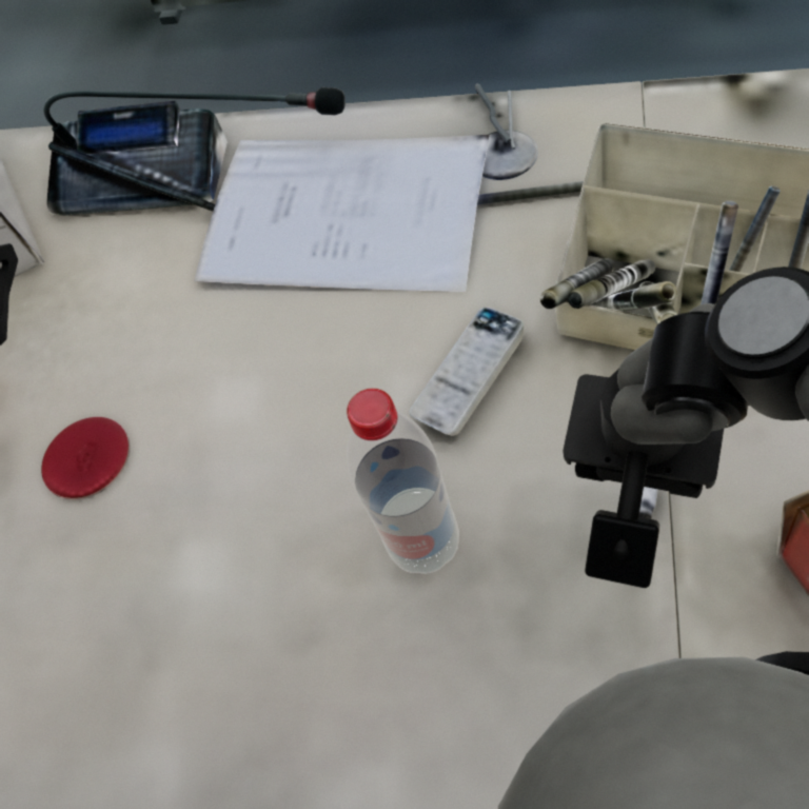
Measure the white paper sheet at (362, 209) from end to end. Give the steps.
Real span ≈ 29.5 cm
Edges: (214, 205), (476, 213)
Span in the image = √((476 − 214)² + (213 − 205)²) = 262 px
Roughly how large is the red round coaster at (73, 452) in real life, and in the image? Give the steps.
Real span ≈ 9.1 cm
Edges: (51, 492), (119, 424)
Span in the image = √((119 − 51)² + (492 − 424)²) = 96 px
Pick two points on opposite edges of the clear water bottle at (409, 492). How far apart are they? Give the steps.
Real span ≈ 6.2 cm
Edges: (367, 513), (442, 477)
Span in the image = √((442 − 367)² + (513 − 477)²) = 83 px
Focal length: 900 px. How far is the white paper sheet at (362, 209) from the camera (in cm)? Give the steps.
Depth = focal length × real span ÷ span in the image = 900 × 29.5 ÷ 262 = 101.3 cm
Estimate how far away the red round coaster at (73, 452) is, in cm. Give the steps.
Depth = focal length × real span ÷ span in the image = 900 × 9.1 ÷ 96 = 85.3 cm
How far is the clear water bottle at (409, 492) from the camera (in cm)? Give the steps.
Depth = focal length × real span ÷ span in the image = 900 × 6.2 ÷ 83 = 67.2 cm
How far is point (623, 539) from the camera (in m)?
0.578
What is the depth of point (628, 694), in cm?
14.9
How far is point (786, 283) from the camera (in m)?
0.448
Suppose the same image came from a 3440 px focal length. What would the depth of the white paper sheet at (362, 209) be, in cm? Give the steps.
Depth = focal length × real span ÷ span in the image = 3440 × 29.5 ÷ 262 = 387.3 cm
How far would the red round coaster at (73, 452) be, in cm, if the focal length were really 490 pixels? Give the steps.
Depth = focal length × real span ÷ span in the image = 490 × 9.1 ÷ 96 = 46.4 cm
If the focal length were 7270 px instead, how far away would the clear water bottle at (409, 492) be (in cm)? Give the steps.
Depth = focal length × real span ÷ span in the image = 7270 × 6.2 ÷ 83 = 543.1 cm
